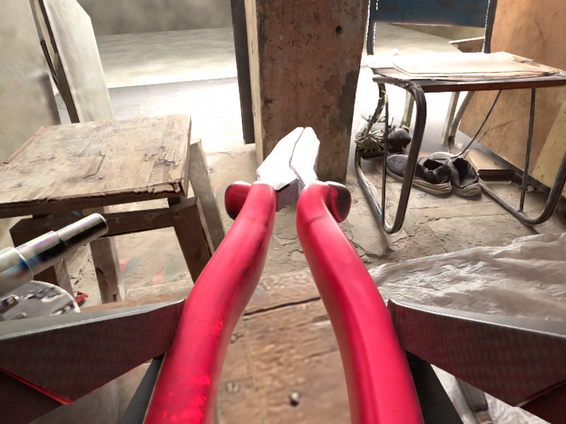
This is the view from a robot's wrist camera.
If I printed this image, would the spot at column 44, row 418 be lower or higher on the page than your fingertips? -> lower
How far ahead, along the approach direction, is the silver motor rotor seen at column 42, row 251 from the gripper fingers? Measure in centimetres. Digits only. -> 6.3
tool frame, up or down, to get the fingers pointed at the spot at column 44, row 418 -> down
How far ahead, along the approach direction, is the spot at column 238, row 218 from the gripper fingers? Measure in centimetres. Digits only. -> 3.0
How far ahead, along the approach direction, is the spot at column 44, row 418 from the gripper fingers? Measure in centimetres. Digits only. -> 3.1
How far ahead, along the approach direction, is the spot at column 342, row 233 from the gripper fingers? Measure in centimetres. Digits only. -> 2.2
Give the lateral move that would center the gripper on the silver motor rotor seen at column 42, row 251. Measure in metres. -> 0.105 to the left
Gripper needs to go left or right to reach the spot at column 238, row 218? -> left
